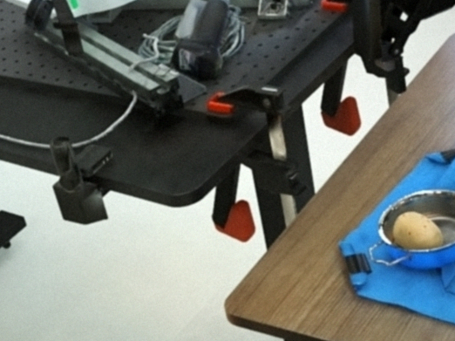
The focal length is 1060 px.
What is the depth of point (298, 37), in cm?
135.5
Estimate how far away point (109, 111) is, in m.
1.336
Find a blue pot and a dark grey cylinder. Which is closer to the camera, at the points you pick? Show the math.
Blue pot: pixel (437, 203), depth ~ 110.5 cm
Dark grey cylinder: pixel (196, 61), depth ~ 129.9 cm
Compare the depths: 110.5 < 129.9
Closer: blue pot
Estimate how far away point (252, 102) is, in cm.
121.9
